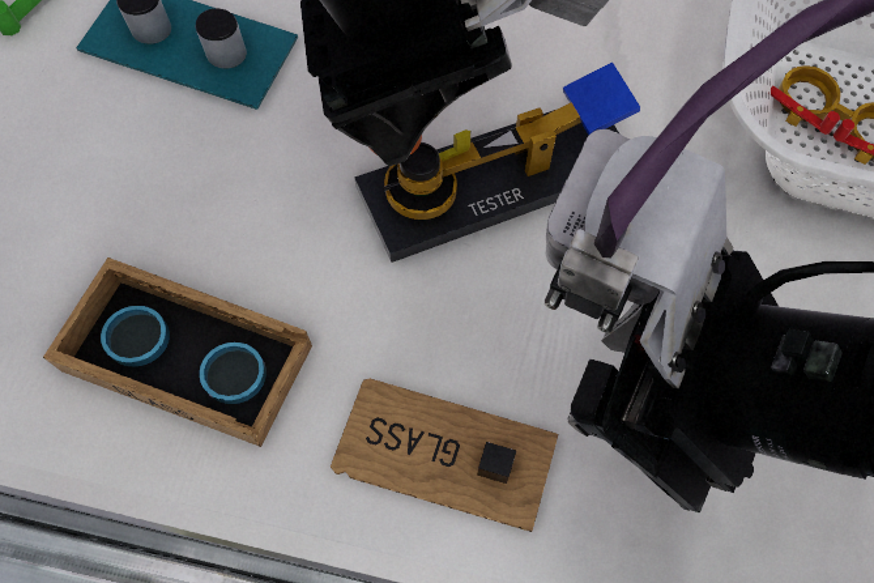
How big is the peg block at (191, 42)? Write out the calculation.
True size ≈ 14.6 cm
Endpoints: (100, 13), (278, 71)
Apparent size = √((278 − 100)² + (71 − 13)²) = 187 px
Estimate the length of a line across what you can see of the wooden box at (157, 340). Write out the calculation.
True size ≈ 14.4 cm
Endpoints: (74, 309), (288, 390)
Apparent size = √((288 − 74)² + (390 − 309)²) = 229 px
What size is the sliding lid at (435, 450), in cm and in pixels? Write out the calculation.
True size ≈ 13.5 cm
Endpoints: (346, 424), (546, 483)
Apparent size = √((546 − 346)² + (483 − 424)²) = 209 px
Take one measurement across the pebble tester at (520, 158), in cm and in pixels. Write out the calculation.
True size ≈ 20.3 cm
Endpoints: (372, 221), (640, 108)
Apparent size = √((640 − 372)² + (221 − 108)²) = 291 px
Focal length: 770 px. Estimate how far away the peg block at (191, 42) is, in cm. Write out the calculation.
Depth = focal length × true size / apparent size = 770 × 14.6 / 187 = 60.1 cm
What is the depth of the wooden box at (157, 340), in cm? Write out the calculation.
Depth = focal length × true size / apparent size = 770 × 14.4 / 229 = 48.4 cm
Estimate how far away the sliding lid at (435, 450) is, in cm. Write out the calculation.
Depth = focal length × true size / apparent size = 770 × 13.5 / 209 = 49.7 cm
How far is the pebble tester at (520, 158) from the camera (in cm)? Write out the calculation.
Depth = focal length × true size / apparent size = 770 × 20.3 / 291 = 53.7 cm
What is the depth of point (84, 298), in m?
0.490
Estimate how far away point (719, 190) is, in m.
0.246
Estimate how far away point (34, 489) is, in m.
0.471
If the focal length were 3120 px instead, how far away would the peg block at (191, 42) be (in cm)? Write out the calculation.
Depth = focal length × true size / apparent size = 3120 × 14.6 / 187 = 243.6 cm
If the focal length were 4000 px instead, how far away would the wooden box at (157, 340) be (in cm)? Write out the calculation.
Depth = focal length × true size / apparent size = 4000 × 14.4 / 229 = 251.5 cm
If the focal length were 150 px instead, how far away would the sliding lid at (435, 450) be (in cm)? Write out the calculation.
Depth = focal length × true size / apparent size = 150 × 13.5 / 209 = 9.7 cm
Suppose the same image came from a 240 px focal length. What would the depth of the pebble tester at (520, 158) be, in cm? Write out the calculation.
Depth = focal length × true size / apparent size = 240 × 20.3 / 291 = 16.7 cm
